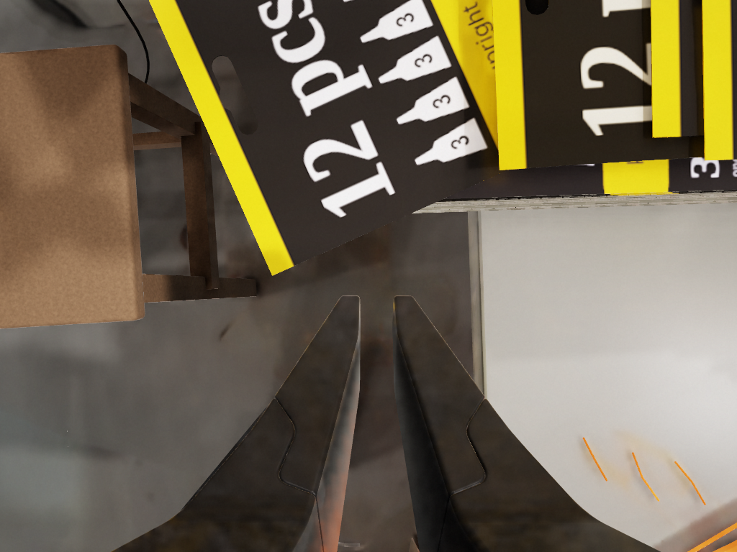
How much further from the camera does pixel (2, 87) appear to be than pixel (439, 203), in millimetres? Measured from the camera, pixel (2, 87) sits behind pixel (439, 203) by 369 millimetres.
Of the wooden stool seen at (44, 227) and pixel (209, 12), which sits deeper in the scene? Seen from the camera, of the wooden stool seen at (44, 227) and pixel (209, 12) the further one is the wooden stool seen at (44, 227).
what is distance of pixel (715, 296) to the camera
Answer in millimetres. The range from the camera to pixel (715, 296) is 195 millimetres.
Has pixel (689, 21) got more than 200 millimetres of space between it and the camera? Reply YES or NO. NO
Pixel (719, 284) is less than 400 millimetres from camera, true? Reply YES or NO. YES
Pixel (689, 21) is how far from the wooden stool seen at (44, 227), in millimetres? The 3D distance between the wooden stool seen at (44, 227) and pixel (689, 21) comes to 592 millimetres.
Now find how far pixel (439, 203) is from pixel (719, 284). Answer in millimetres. The direct distance between pixel (719, 284) and pixel (439, 203) works out to 121 millimetres.
